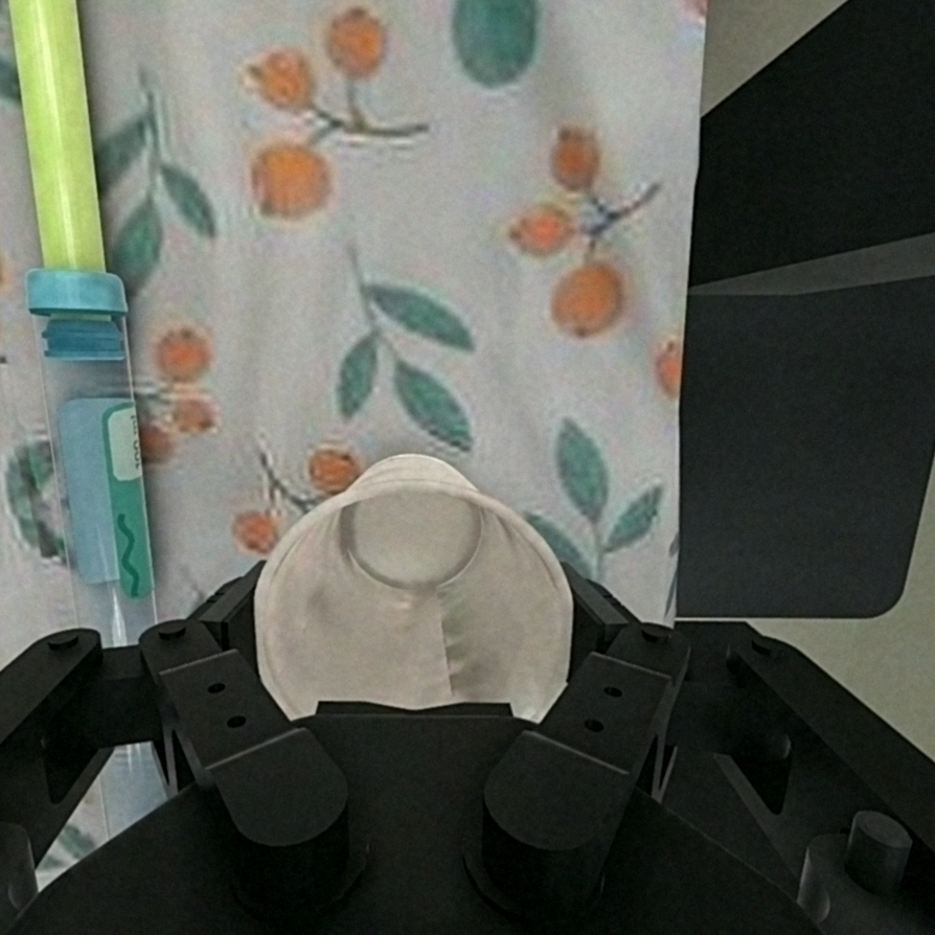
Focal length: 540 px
teleop check: sideways distance from claw to the clear plastic tube at x=97, y=506?

Left: 4.7in

What's the distance from my viewpoint to the clear plastic tube at x=97, y=506?

~8.0in

How much higher or lower than the tool line is the clear plastic tube at x=97, y=506, as seen by the wrist camera?

Up: 0.3in

